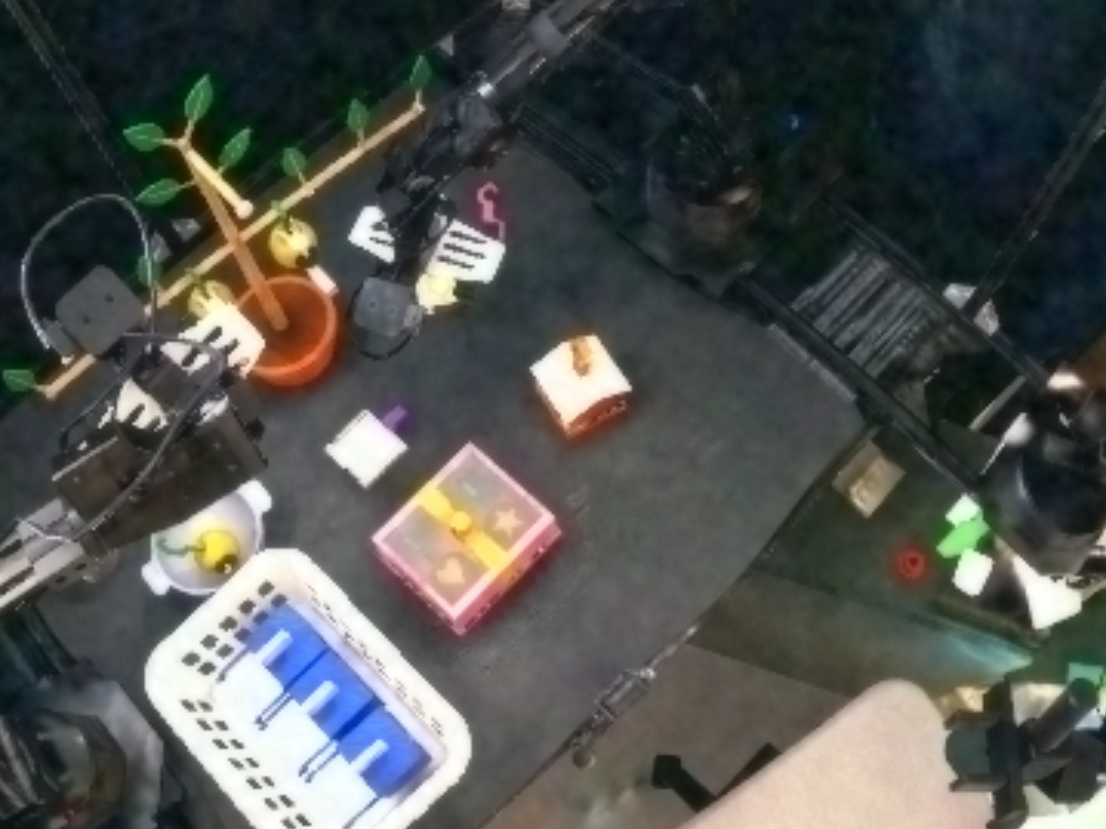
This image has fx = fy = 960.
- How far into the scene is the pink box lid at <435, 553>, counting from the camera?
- Close to 914 mm.
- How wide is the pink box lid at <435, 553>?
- 138 mm or so.
